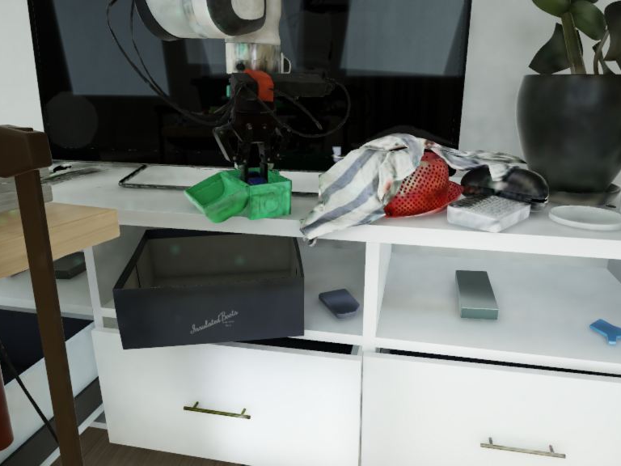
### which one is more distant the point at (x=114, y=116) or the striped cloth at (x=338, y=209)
The point at (x=114, y=116)

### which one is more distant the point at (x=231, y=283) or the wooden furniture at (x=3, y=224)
The point at (x=231, y=283)

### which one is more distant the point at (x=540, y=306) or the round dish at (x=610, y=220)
The point at (x=540, y=306)

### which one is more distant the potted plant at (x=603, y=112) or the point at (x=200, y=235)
The point at (x=200, y=235)

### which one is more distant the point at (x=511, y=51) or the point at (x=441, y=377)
The point at (x=511, y=51)

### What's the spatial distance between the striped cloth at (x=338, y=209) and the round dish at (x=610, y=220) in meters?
About 0.442m

